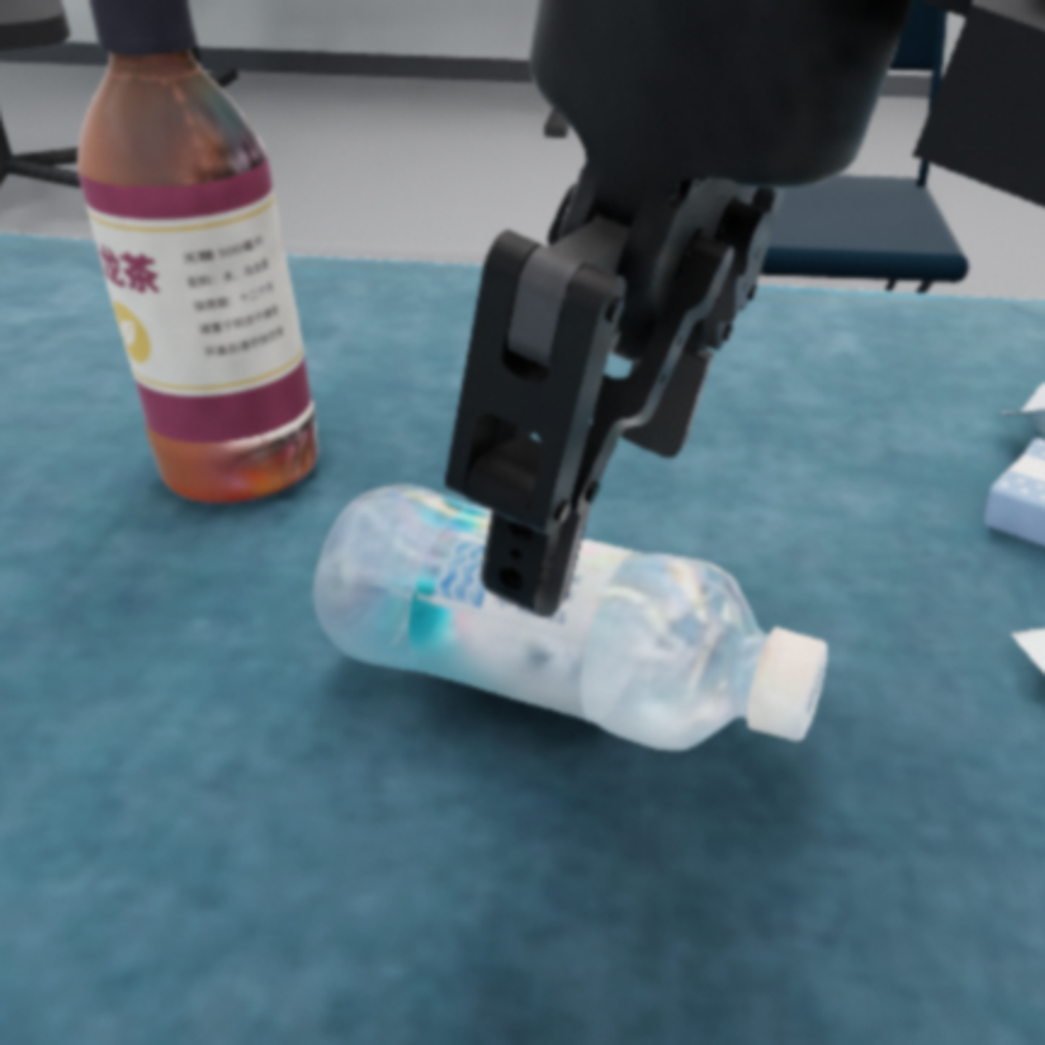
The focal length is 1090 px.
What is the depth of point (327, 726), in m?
0.34
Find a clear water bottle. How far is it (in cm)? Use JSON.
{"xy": [400, 569], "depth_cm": 33.1}
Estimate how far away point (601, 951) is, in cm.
28.2
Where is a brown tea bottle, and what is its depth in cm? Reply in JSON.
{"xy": [148, 165], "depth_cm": 36.7}
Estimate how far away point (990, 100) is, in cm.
17.8
